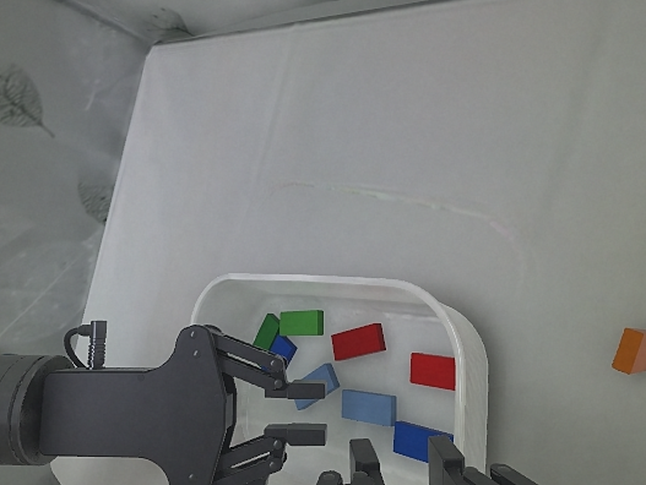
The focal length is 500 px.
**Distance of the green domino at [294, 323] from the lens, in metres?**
0.410 metres

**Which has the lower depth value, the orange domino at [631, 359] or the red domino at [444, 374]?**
The orange domino

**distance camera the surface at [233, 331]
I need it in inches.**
17.3 inches

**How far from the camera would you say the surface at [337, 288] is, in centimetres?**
34.0 centimetres

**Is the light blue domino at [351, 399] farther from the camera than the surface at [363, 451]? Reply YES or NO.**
YES

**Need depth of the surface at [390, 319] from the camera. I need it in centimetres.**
36.0 centimetres

